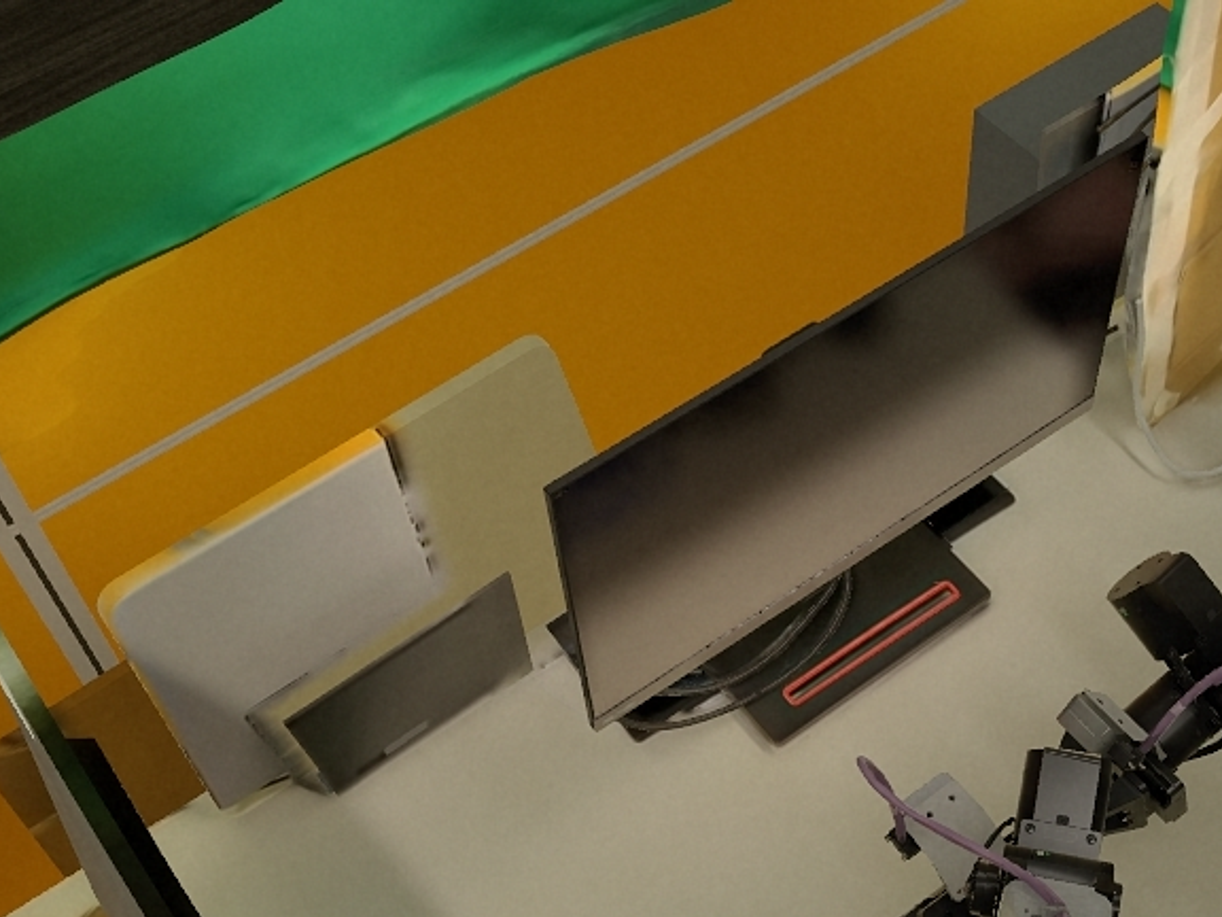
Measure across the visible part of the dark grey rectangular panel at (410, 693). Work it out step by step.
Actual size ≈ 19.3 cm
Endpoints: (312, 759), (521, 619)
Apparent size = √((521 - 312)² + (759 - 619)²) = 252 px
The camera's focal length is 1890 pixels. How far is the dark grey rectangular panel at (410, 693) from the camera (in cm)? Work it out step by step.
Depth = focal length × actual size / apparent size = 1890 × 19.3 / 252 = 144.8 cm
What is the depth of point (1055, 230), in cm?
129.4
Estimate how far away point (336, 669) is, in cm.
144.2
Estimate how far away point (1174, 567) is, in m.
1.337
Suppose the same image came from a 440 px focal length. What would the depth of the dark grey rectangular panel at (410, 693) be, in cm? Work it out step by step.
Depth = focal length × actual size / apparent size = 440 × 19.3 / 252 = 33.7 cm
